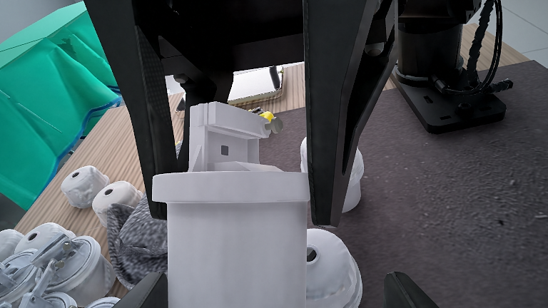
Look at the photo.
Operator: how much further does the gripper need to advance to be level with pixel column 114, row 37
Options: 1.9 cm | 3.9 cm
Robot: 3.9 cm
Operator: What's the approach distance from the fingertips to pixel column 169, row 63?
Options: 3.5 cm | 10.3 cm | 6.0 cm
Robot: 6.0 cm
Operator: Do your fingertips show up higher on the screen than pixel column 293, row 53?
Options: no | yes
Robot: no
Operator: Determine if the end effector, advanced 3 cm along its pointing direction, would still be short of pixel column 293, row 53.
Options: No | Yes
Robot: Yes
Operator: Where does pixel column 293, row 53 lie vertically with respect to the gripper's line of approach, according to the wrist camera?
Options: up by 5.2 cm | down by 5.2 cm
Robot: up by 5.2 cm
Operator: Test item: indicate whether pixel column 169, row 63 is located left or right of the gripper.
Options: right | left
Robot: left
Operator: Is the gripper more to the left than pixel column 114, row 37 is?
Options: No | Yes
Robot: No
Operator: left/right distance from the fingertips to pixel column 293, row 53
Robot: right by 0.7 cm
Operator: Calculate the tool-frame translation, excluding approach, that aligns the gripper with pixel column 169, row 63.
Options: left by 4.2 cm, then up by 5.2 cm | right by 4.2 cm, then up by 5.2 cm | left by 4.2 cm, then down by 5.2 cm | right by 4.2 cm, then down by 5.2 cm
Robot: left by 4.2 cm, then up by 5.2 cm
